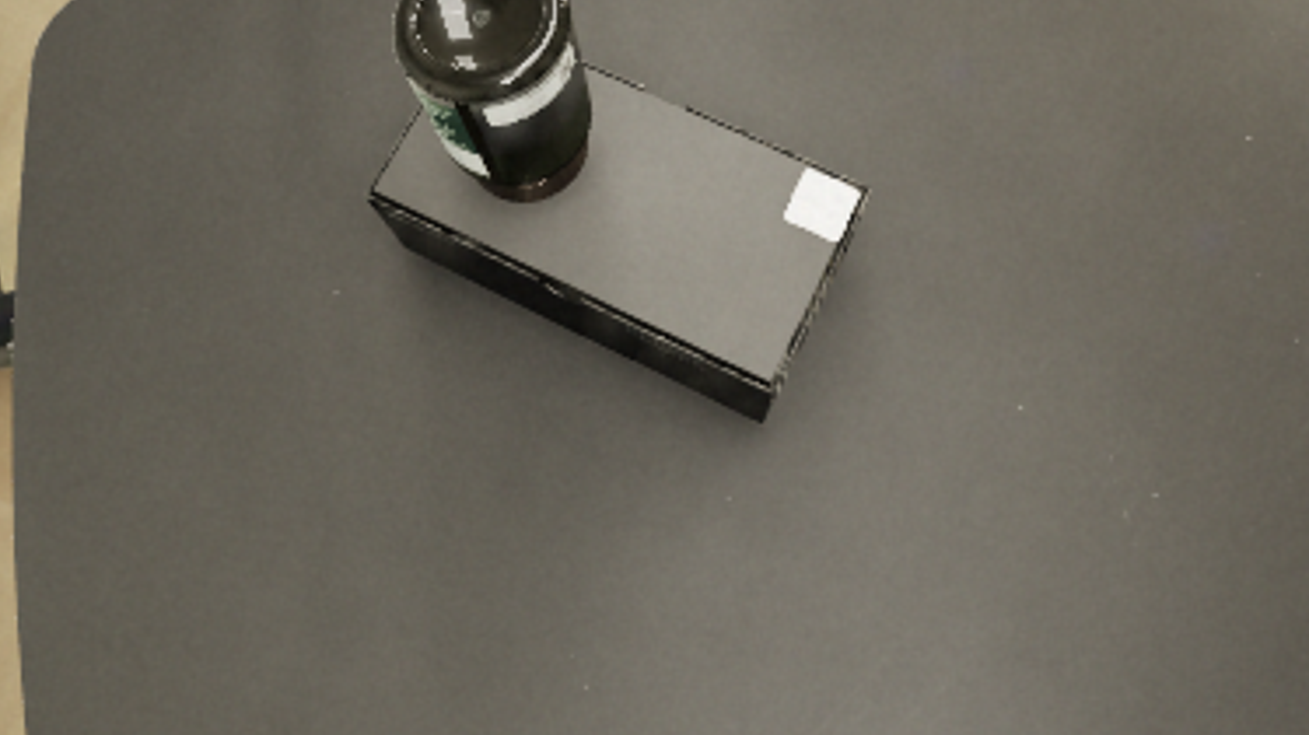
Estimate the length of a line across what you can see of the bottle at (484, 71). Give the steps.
True size ≈ 6.2 cm
Opposite edges: (420, 104), (573, 28)
Apparent size = √((573 - 420)² + (104 - 28)²) = 171 px
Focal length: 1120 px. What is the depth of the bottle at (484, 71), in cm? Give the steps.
Depth = focal length × true size / apparent size = 1120 × 6.2 / 171 = 40.6 cm
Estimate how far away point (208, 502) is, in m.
0.539
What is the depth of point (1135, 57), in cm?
55.7
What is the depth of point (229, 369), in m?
0.558
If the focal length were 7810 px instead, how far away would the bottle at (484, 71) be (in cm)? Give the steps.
Depth = focal length × true size / apparent size = 7810 × 6.2 / 171 = 283.2 cm
